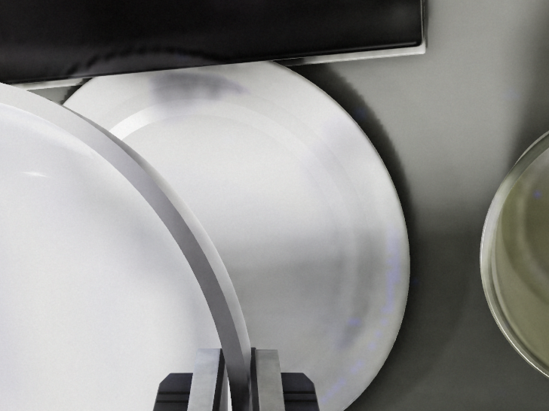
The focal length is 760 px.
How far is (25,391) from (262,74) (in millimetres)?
141

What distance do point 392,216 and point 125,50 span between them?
0.118 meters

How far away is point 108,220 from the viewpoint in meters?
0.185

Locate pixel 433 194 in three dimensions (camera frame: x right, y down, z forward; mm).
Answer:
(59, -4, 283)

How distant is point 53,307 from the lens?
196mm

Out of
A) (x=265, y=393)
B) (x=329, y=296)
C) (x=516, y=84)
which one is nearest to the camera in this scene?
(x=265, y=393)

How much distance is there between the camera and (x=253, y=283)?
11.92 inches

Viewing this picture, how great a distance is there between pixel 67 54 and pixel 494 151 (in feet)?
0.542

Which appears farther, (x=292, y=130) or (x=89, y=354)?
(x=292, y=130)

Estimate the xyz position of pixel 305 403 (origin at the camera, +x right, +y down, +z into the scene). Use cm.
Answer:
(0.6, 3.7, 14.0)

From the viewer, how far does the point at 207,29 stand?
0.920 feet

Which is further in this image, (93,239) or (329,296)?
(329,296)

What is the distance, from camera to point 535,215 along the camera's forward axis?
0.273 m

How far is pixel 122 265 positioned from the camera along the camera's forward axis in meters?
0.186

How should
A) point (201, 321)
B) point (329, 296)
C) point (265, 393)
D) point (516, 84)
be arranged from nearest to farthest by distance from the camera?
point (265, 393) → point (201, 321) → point (516, 84) → point (329, 296)

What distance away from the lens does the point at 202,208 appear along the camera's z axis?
0.992ft

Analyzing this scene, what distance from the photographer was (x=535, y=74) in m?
0.267

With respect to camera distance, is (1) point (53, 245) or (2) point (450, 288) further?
(2) point (450, 288)

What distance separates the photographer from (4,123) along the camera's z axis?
17.3cm

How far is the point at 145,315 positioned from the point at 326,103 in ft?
0.399

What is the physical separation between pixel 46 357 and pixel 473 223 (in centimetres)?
16.0

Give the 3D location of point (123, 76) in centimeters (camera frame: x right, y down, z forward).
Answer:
(-5.9, -5.0, 29.6)
